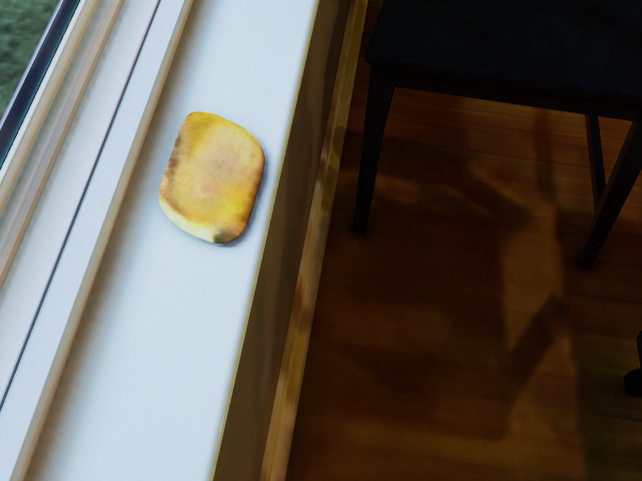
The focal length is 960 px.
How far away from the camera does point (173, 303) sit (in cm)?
55.6

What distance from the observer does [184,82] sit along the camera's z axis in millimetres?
671

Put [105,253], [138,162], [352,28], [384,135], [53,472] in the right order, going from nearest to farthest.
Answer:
1. [53,472]
2. [105,253]
3. [138,162]
4. [384,135]
5. [352,28]

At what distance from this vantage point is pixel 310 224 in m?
1.755

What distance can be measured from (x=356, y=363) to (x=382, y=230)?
307mm

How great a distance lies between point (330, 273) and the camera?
1800mm

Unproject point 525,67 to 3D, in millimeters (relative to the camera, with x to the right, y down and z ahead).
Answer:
(316, -268, 1493)

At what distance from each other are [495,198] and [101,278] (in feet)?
4.800

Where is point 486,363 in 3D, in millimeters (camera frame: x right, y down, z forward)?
(291, 217, 1699)

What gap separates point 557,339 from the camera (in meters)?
1.740

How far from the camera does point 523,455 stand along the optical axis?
5.228 ft

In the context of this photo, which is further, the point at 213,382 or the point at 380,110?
the point at 380,110

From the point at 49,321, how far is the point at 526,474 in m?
1.206

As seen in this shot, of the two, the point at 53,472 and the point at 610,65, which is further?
the point at 610,65

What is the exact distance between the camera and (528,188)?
196.3 cm

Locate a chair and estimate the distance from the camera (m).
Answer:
(619, 49), 1.531 m

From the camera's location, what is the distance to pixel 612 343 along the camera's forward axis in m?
1.742

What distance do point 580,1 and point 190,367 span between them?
1.273 meters
